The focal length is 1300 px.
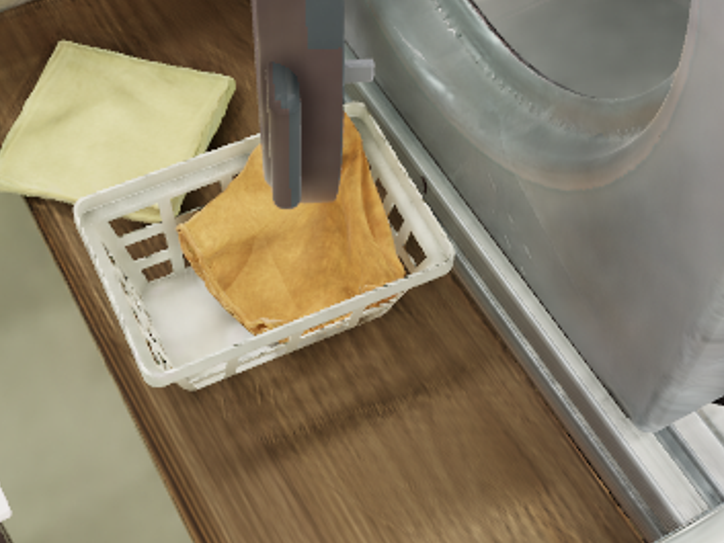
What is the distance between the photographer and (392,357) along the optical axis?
62.2 centimetres

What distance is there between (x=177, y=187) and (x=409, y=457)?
0.542ft

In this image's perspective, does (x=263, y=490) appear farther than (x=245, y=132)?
No

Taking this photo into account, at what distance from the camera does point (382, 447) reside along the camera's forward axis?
0.598 m

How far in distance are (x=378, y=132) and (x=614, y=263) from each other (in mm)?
145

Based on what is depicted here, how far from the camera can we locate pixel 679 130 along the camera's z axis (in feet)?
1.445

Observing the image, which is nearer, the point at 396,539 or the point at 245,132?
the point at 396,539

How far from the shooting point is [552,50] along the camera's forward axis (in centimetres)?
59.3

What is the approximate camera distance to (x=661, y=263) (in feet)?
1.601

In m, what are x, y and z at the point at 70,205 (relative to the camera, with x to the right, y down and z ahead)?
(-0.150, -0.034, 0.660)

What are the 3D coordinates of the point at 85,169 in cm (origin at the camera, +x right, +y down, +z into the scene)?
(-14.4, -5.3, 66.5)

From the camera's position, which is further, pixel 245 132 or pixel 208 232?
pixel 245 132

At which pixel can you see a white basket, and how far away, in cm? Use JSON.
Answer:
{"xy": [224, 351], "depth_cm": 54.7}

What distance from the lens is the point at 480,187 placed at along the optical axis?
0.602 m

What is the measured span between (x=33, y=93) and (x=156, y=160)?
0.082 m

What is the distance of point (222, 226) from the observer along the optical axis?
60.6 cm

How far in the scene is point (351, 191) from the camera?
1.990 ft

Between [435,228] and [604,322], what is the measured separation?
0.289ft
